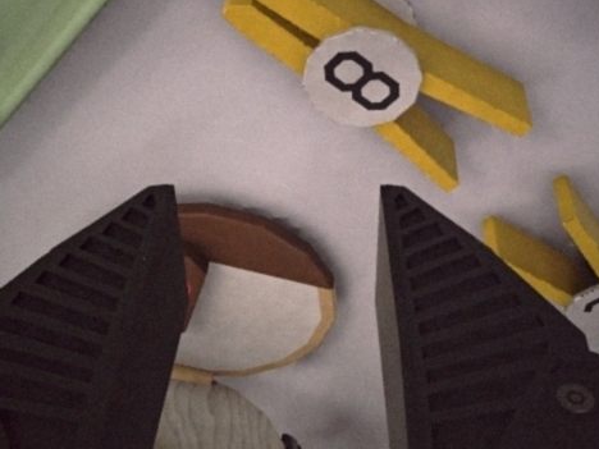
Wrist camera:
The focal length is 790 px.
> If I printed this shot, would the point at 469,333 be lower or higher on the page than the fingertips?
lower
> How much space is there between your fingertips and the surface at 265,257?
94 millimetres
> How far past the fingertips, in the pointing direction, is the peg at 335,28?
44 millimetres
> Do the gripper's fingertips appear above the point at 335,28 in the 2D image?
no
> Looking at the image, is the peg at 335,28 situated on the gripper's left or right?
right
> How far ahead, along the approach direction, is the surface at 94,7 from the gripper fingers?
52 millimetres
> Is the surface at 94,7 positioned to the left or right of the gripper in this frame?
left
